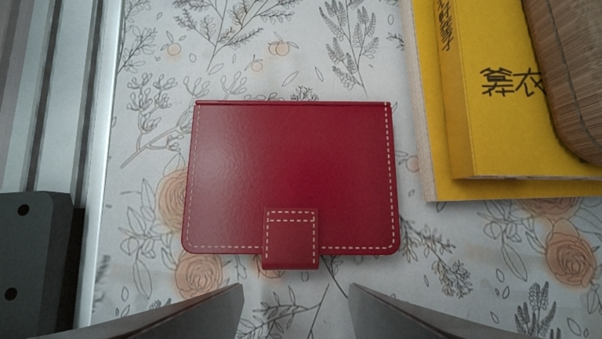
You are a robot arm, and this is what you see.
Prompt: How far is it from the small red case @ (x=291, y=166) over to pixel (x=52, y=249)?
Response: About 12.9 centimetres.

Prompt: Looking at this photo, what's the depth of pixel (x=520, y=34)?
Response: About 10.3 centimetres.

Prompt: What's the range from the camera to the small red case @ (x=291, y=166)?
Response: About 10.6 centimetres.

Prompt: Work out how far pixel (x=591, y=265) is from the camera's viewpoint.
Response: About 11.4 centimetres.

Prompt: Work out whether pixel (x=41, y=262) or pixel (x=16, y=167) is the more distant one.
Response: Pixel (x=16, y=167).

